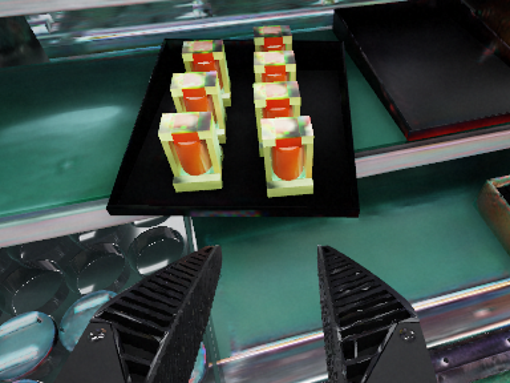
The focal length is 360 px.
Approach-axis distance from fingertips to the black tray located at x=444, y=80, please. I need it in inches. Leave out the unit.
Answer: 9.4
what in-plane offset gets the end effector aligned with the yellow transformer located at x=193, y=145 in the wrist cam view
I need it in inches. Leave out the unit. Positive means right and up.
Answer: (-2.2, 0.5)
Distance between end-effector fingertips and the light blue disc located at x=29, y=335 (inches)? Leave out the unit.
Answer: 12.8
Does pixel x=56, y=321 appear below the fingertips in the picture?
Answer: yes
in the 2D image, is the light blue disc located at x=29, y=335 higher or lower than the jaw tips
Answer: lower
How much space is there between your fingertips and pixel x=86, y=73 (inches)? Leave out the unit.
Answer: 12.7
